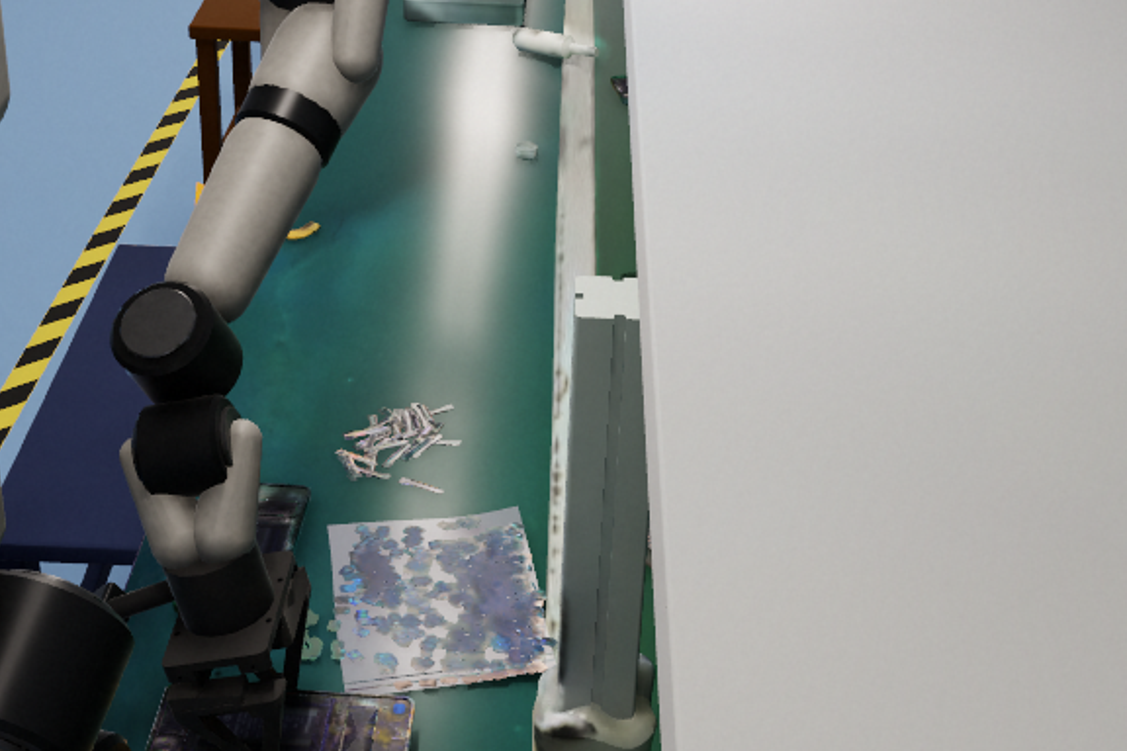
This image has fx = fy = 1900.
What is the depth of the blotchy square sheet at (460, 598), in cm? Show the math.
Physical size ≈ 15.0 cm
Endpoints: (332, 611), (543, 591)
Size in the image = √((543 − 332)² + (611 − 591)²) = 212 px
Distance from the camera = focal length × physical size / size in the image = 1900 × 15.0 / 212 = 134.4 cm
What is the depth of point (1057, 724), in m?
0.597
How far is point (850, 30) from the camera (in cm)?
113.9
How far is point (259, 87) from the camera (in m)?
1.178
